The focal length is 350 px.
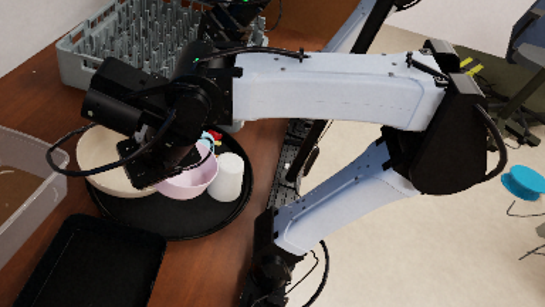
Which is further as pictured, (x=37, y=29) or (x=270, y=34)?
(x=270, y=34)

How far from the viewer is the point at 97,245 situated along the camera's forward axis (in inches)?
22.64

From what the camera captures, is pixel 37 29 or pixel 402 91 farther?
pixel 37 29

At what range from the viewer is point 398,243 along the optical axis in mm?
1785

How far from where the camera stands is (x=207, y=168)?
597 mm

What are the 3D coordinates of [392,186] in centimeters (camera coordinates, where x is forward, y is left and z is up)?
(39.9, -12.4, -3.7)

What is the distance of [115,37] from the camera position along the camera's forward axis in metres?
0.989

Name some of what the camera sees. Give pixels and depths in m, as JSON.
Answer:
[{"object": "clear plastic bin", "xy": [20, 199], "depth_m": 0.585}]

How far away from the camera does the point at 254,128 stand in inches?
36.66

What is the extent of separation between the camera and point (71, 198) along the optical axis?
0.627m

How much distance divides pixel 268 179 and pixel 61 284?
47.4 cm

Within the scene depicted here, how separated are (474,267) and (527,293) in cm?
23.7

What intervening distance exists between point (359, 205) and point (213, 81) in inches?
9.30

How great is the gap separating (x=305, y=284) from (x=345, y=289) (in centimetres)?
17.5

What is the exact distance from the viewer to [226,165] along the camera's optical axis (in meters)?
0.683

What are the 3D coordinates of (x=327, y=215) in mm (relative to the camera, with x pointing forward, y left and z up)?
(451, -64, -79)

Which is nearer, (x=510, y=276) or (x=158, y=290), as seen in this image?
(x=158, y=290)

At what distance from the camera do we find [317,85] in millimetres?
323
